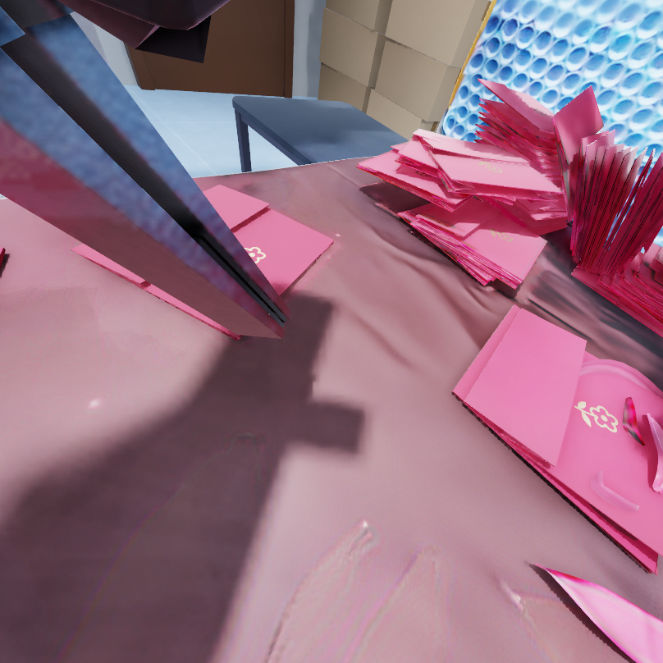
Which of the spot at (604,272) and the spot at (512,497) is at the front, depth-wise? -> That would be the spot at (512,497).
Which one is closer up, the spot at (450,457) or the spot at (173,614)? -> the spot at (173,614)
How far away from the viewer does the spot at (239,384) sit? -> Maybe 0.16 meters.
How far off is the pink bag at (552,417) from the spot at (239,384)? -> They're about 0.21 meters apart.
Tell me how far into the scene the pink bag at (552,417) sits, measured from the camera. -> Approximately 0.16 meters.
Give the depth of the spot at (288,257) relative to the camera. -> Looks like 0.23 meters.
